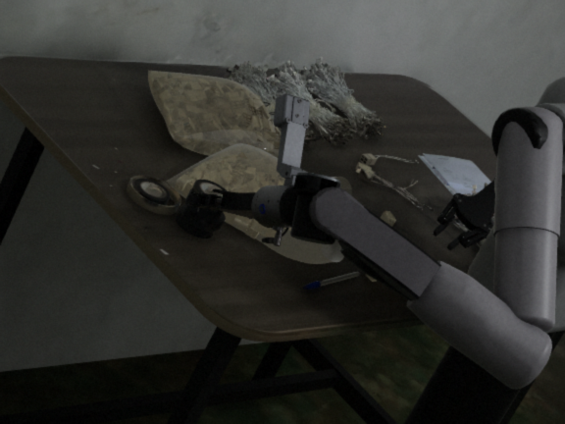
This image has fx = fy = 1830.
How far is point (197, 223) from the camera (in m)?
2.78
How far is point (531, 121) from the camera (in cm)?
247.8
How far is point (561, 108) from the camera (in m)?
2.54
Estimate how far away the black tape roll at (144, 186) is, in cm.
276.8
